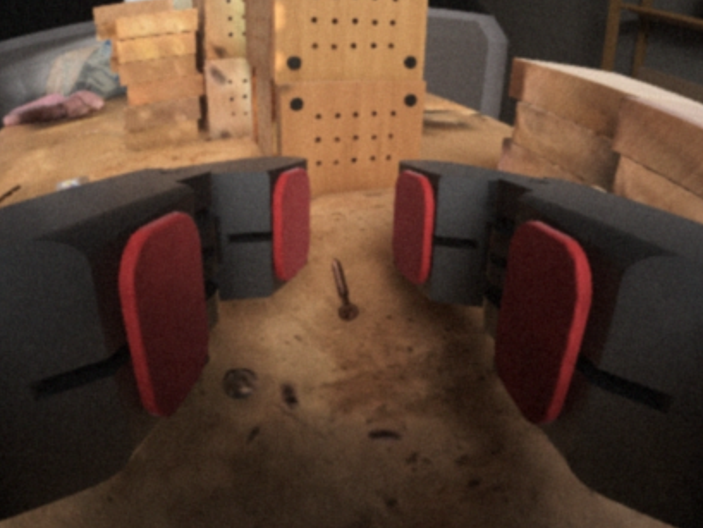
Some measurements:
depth from camera for the wooden block seen at (189, 104)
(Unit: millimetres)
330
Please give distance of the dark screw seen at (346, 312) from the wooden block seen at (189, 104). (Unit: millimetres)
263
What's the depth of the dark screw seen at (346, 312) in this frame (millimetres)?
161
Please report the distance between the lens and the spot at pixel (451, 265). (Unit: millimetres)
124
How much distance separates the camera from the spot at pixel (466, 430) (millimetres)?
122
I'd like the distance from the camera to the spot at pixel (315, 503). (Unit: millimetres)
101
What's the depth to the spot at pixel (662, 128) (millimetres)?
100
